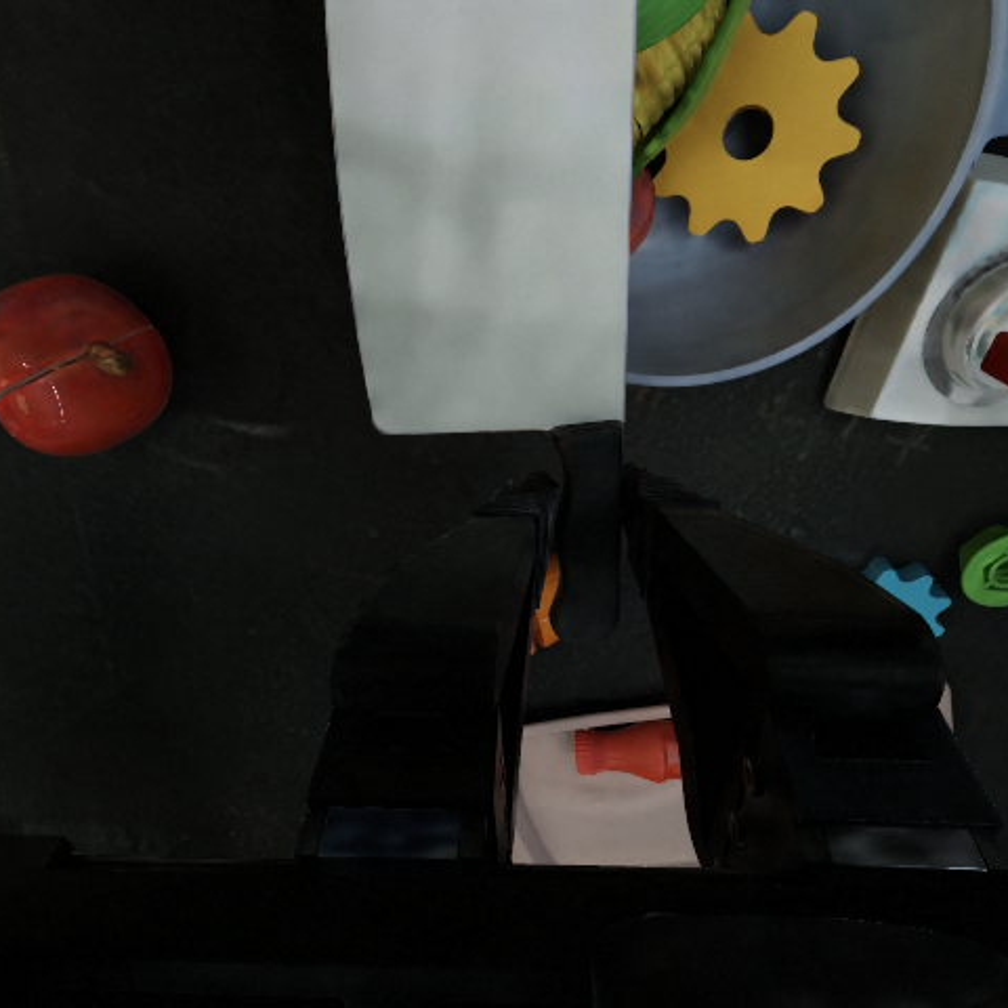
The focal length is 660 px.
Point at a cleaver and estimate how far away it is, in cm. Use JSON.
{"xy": [486, 225], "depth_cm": 11.9}
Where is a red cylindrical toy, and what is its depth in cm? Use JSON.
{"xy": [622, 750], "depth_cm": 29.5}
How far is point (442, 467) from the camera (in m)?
0.248
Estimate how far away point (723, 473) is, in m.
0.245
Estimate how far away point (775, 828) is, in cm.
7.3
